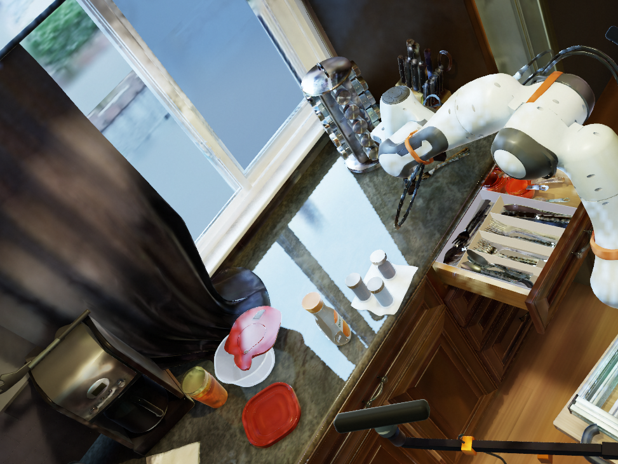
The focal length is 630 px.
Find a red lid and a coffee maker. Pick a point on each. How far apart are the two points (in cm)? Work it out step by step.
Red lid: pixel (277, 412), depth ≈ 160.2 cm
Coffee maker: pixel (94, 359), depth ≈ 148.4 cm
Difference across the image ≈ 44.3 cm
Depth difference = 160.2 - 148.4 = 11.8 cm
Distance = √(difference across the image² + depth difference²) = √(44.3² + 11.8²) = 45.8 cm
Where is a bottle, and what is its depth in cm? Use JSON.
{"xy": [324, 322], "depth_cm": 156.5}
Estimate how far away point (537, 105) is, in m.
1.093
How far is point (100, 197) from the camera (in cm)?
157.0
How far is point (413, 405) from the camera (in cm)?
107.0
